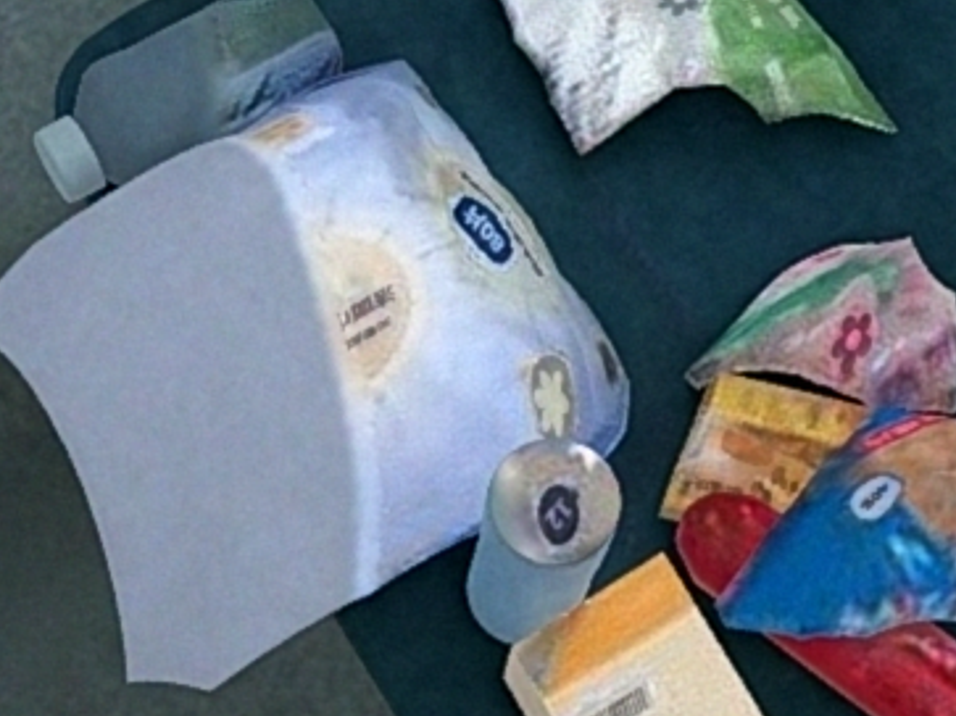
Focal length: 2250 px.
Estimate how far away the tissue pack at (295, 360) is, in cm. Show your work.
Actual span ≈ 23.0 cm
Edge pixels: (84, 486), (531, 221)
Span in pixels = √((531 − 84)² + (486 − 221)²) = 520 px
Distance from the camera = focal length × actual span ÷ span in pixels = 2250 × 23.0 ÷ 520 = 99.5 cm
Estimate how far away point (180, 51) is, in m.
1.038
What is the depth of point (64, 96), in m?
1.090
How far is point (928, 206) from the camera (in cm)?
109.4
